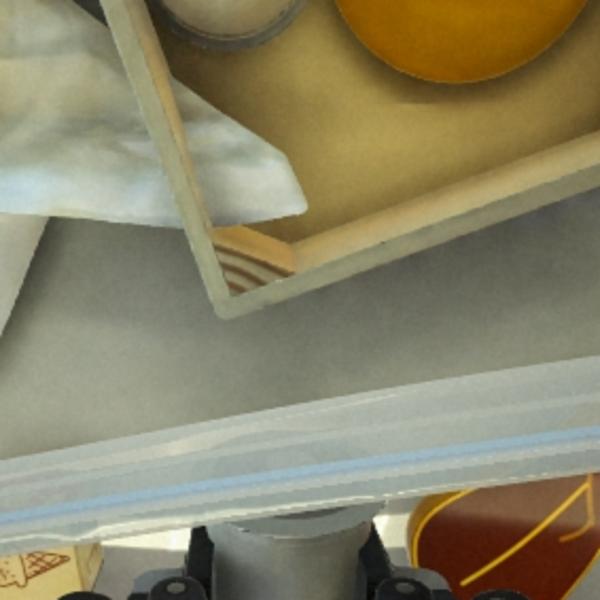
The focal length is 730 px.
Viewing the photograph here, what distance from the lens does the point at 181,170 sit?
0.504ft

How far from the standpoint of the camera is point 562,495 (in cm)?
22.2

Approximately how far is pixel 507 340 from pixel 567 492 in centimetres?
4.9

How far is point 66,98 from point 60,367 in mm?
78

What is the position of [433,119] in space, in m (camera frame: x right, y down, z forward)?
(0.036, -0.049, 0.213)

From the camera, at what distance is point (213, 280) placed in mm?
158

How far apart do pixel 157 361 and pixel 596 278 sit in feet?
0.439

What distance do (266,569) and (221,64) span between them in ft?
0.436

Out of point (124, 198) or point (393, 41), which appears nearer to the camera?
point (124, 198)

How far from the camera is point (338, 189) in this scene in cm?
21.4

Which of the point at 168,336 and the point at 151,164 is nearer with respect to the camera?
the point at 151,164

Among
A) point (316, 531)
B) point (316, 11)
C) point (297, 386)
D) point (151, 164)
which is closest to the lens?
point (316, 531)

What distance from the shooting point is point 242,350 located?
0.224 m

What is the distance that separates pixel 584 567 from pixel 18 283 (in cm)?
19.1

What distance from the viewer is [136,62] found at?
150 millimetres

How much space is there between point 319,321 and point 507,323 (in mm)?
57

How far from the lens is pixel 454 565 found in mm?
224

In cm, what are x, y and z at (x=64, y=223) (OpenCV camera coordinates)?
(-6.9, -2.2, 21.4)

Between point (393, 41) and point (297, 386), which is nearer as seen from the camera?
point (393, 41)

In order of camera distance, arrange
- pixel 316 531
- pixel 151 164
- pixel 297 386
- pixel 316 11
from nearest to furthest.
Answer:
pixel 316 531
pixel 151 164
pixel 316 11
pixel 297 386

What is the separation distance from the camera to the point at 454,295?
225 mm

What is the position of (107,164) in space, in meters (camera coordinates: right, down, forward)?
(-0.047, -0.032, 0.180)

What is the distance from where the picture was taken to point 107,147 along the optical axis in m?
0.185
